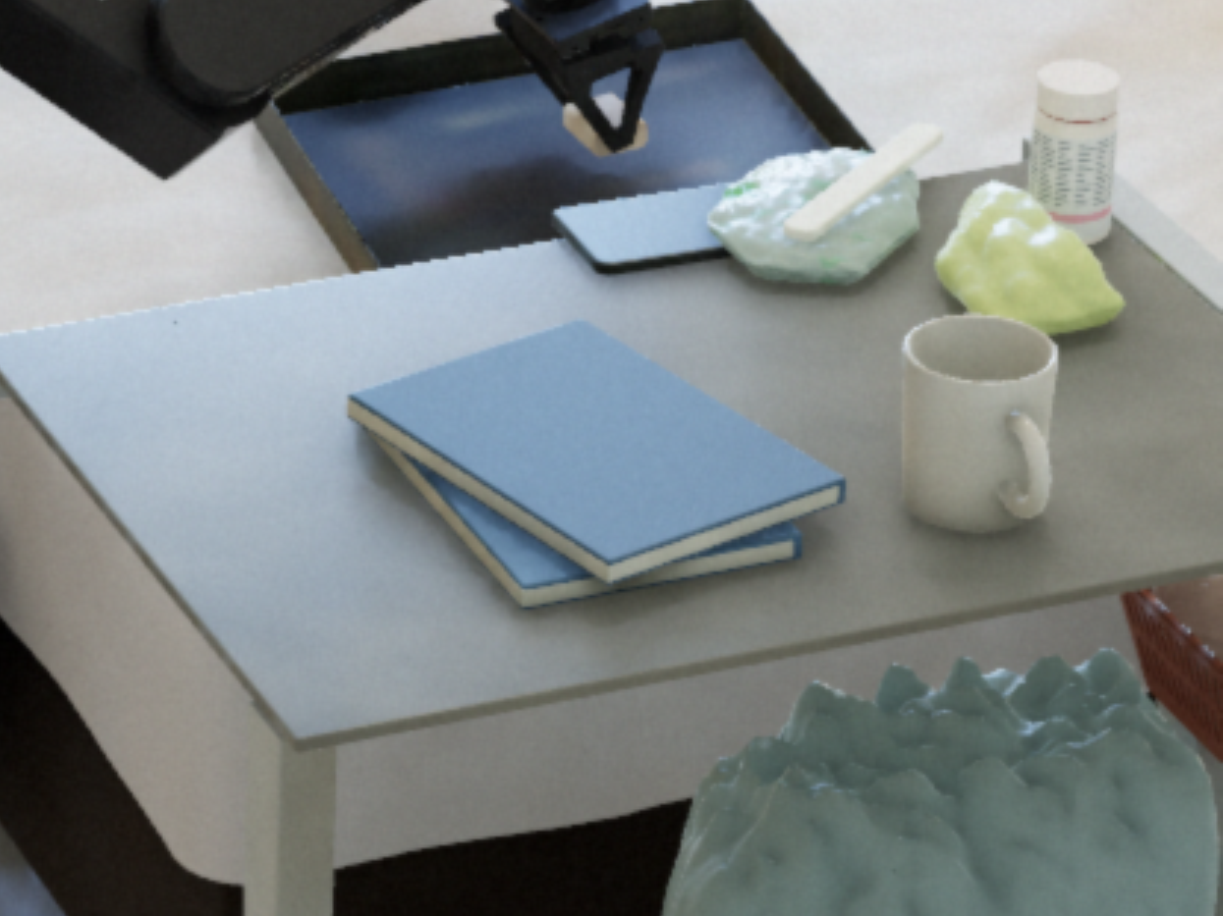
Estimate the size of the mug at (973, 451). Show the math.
True span ≈ 11.0 cm
Edges: (968, 532), (984, 315)
Span in the image = sqrt((984 - 968)^2 + (532 - 315)^2) = 218 px
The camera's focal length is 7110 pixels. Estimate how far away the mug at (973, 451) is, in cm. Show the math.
Depth = focal length * true span / span in the image = 7110 * 11.0 / 218 = 358.8 cm
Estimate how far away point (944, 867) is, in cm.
353.8
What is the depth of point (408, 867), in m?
4.027
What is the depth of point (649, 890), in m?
4.102
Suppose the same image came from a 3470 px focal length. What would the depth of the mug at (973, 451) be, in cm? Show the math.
Depth = focal length * true span / span in the image = 3470 * 11.0 / 218 = 175.1 cm
